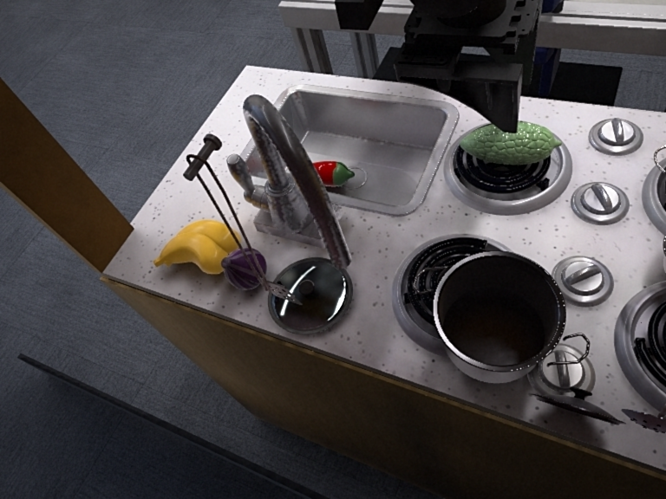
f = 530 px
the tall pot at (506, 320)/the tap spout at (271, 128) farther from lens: The tall pot.
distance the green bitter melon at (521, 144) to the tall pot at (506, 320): 7.1 inches.
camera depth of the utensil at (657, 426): 13.8 inches.
